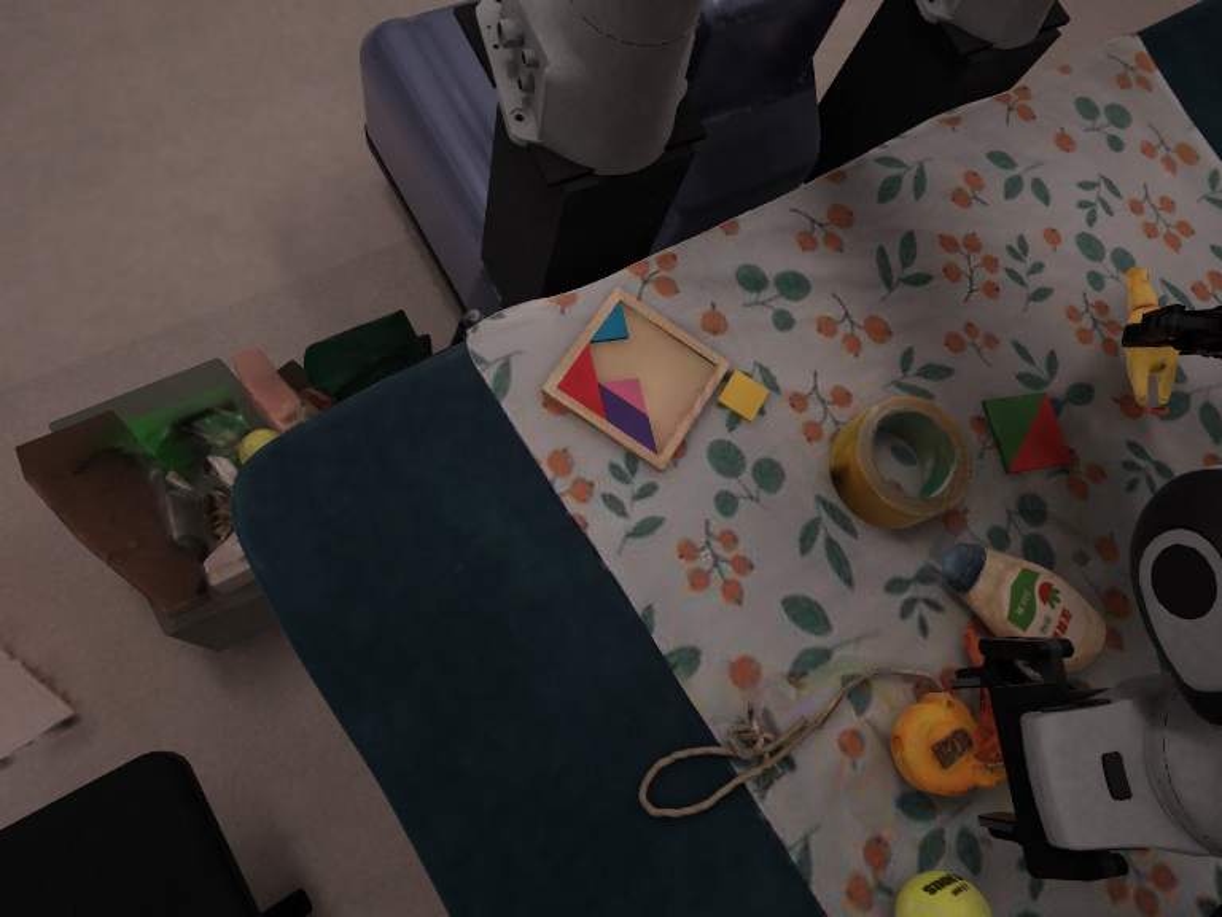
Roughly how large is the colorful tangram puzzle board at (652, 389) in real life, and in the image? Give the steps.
Actual size ≈ 11.9 cm
Edge pixels: (578, 339), (695, 418)
Size in pixels = √((695 − 578)² + (418 − 339)²) = 141 px
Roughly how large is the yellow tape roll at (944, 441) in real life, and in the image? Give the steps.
Actual size ≈ 11.4 cm
Edge pixels: (843, 502), (957, 426)
Size in pixels = √((957 − 843)² + (502 − 426)²) = 137 px
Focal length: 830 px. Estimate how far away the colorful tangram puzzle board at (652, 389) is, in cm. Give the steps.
Distance = focal length × actual size / size in pixels = 830 × 11.9 / 141 = 70.0 cm
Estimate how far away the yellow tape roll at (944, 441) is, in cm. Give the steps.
Distance = focal length × actual size / size in pixels = 830 × 11.4 / 137 = 69.1 cm
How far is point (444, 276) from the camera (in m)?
1.32
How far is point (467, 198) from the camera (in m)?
1.12
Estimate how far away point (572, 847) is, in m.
0.59
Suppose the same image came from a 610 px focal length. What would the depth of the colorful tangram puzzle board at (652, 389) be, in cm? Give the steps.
Distance = focal length × actual size / size in pixels = 610 × 11.9 / 141 = 51.5 cm
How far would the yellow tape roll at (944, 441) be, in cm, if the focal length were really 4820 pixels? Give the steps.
Distance = focal length × actual size / size in pixels = 4820 × 11.4 / 137 = 401.1 cm
